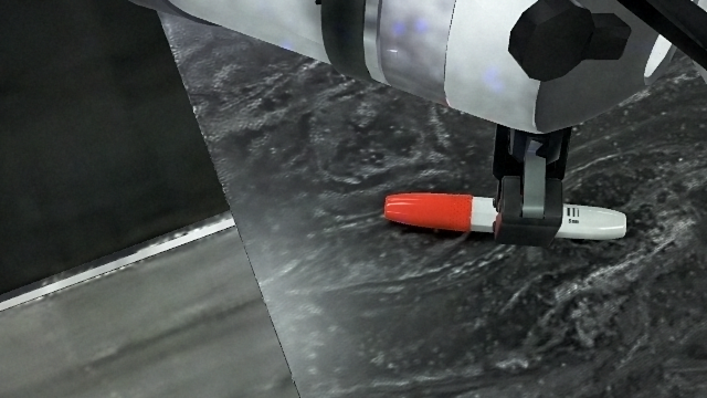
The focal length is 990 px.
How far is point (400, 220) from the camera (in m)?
0.577
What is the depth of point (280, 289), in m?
0.572
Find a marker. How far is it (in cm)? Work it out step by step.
Location: (574, 226)
Opposite edges: (590, 238), (592, 206)
Span in the image = sqrt((592 - 590)^2 + (238 - 206)^2) = 32 px
True span: about 1.9 cm
Depth = focal length * true span / span in the image = 990 * 1.9 / 32 = 58.8 cm
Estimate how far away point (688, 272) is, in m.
0.558
